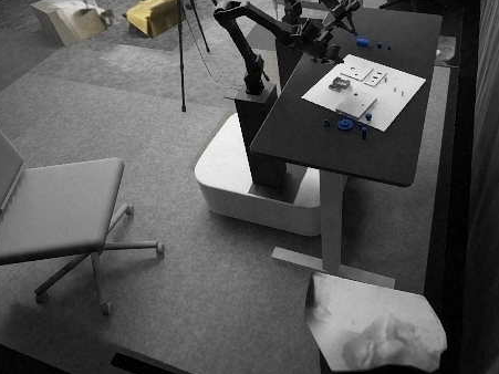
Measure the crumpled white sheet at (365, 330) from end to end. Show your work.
Actual span ≈ 44.1 cm
Edges: (304, 317), (446, 349)
Span in the image = √((446 − 304)² + (349 − 317)²) = 146 px
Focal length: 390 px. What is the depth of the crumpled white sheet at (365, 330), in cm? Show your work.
Depth = focal length × actual span / span in the image = 390 × 44.1 / 146 = 117.8 cm
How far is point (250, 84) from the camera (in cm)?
164.8
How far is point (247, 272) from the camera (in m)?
2.06
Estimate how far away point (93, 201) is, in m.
1.77
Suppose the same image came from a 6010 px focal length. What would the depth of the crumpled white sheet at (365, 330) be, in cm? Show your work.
Depth = focal length × actual span / span in the image = 6010 × 44.1 / 146 = 1815.3 cm
